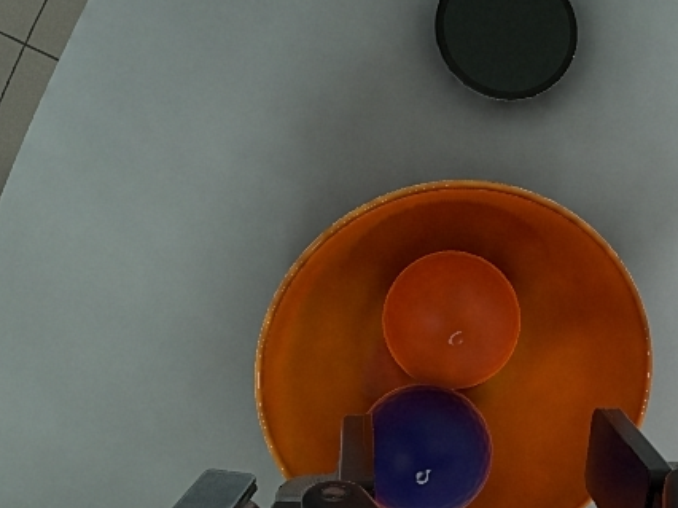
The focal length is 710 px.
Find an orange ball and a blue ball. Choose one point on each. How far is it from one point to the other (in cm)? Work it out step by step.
Orange ball: pixel (451, 333), depth ≈ 19.6 cm
Blue ball: pixel (455, 441), depth ≈ 19.5 cm
Gap in the image plane ≈ 3.0 cm
Depth gap = 19.6 - 19.5 = 0.1 cm
Distance = √(gap in the image plane² + depth gap²) = √(3.0² + 0.1²) = 3.0 cm
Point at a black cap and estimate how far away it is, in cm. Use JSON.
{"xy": [486, 18], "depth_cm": 20.5}
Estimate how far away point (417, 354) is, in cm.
20.2
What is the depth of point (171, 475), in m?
0.265
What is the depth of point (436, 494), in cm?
19.5
